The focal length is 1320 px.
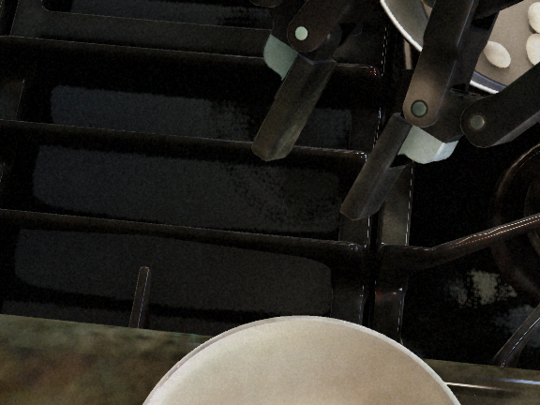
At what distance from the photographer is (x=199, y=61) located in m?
0.686

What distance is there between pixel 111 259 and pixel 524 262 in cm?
21.5

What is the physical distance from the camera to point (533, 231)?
0.671 m

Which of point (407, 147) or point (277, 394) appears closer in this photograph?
point (407, 147)

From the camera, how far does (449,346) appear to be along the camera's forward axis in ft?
2.189

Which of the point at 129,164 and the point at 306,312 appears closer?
the point at 306,312

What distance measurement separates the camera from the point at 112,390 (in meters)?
0.487

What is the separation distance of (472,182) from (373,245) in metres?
0.065

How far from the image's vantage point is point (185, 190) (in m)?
0.714

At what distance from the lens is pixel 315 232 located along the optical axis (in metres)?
0.699

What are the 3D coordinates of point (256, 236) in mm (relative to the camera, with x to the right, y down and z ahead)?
(-7, 16, 637)

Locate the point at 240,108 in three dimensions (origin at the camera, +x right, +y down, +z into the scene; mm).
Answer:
(-16, -52, 736)

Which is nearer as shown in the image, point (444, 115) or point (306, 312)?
point (444, 115)

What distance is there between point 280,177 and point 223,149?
2.41 inches

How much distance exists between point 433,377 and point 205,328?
274 mm

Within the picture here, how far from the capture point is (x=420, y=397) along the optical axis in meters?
0.432

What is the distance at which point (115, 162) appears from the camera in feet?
2.373

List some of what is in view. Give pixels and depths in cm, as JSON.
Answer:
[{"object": "pumpkin seed", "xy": [500, 54], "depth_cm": 67.1}, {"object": "stove grate", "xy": [386, 254], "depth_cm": 63.3}]
